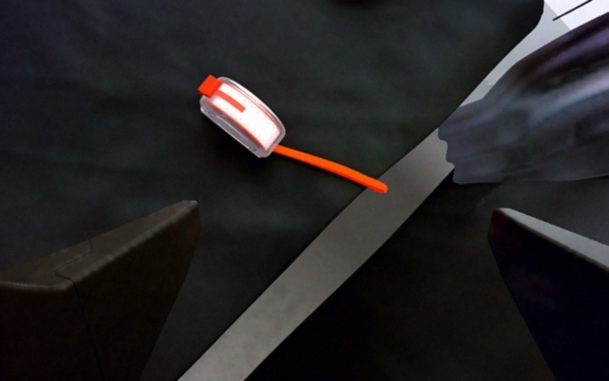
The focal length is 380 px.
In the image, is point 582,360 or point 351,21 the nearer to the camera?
point 582,360

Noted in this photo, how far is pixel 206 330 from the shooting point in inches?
11.40

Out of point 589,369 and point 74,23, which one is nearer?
point 589,369

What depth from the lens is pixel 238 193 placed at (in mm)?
295

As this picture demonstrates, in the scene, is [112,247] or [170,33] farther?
[170,33]

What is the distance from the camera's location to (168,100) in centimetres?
28.8

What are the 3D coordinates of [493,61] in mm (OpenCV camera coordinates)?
(166, -113, 330)

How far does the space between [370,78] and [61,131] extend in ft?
0.793

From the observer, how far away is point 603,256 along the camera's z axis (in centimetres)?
7.5

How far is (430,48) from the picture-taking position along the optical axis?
1.053 feet

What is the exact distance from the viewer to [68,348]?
6.3 cm

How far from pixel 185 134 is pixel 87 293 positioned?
23.7 centimetres

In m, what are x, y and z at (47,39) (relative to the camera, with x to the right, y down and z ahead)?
(-0.189, -0.111, 0.276)

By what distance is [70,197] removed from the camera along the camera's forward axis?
27.6cm

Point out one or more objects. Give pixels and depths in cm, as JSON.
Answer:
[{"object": "tape measure", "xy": [227, 104], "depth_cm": 23.7}]

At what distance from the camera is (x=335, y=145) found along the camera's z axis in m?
0.307

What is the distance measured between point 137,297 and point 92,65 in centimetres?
26.0

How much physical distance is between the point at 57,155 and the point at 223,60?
5.58 inches
